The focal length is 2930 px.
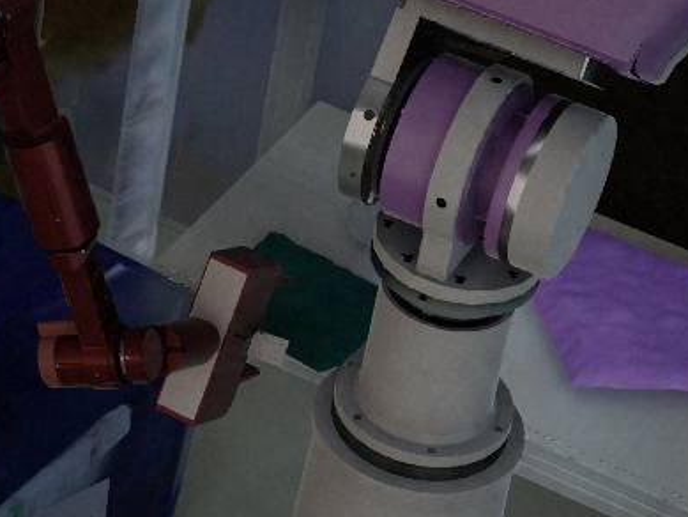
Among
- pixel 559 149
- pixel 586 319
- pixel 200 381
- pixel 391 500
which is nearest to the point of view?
pixel 559 149

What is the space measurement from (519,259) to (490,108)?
0.106m

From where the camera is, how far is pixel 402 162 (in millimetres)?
2010

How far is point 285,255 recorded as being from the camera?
303.3 centimetres

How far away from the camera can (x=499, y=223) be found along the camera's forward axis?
6.558 ft

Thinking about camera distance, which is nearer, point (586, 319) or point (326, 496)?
point (326, 496)

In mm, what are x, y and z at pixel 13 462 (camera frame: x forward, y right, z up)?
(3117, -352, -218)

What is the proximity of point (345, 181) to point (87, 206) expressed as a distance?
0.534 m

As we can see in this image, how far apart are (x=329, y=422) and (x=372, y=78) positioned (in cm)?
29.7

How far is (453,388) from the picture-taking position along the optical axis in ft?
6.950

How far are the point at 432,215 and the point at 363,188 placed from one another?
6.1 cm

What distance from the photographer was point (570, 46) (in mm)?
1978

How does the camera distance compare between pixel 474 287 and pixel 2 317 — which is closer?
pixel 474 287

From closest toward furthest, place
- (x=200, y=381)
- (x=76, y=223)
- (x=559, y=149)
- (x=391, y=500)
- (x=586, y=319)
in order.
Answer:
(x=559, y=149) < (x=391, y=500) < (x=76, y=223) < (x=200, y=381) < (x=586, y=319)

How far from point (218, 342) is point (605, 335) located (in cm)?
45.7

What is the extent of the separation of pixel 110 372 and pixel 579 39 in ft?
2.547

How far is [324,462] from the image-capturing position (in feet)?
7.158

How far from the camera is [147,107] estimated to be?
287.1 cm

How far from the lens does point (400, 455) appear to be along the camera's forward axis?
84.13 inches

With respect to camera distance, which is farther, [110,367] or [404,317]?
[110,367]

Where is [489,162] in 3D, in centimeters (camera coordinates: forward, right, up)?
(201.2, 9.9, 6.6)

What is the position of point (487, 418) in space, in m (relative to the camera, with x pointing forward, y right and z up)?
(2.170, 0.106, -0.118)

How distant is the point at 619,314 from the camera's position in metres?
3.007
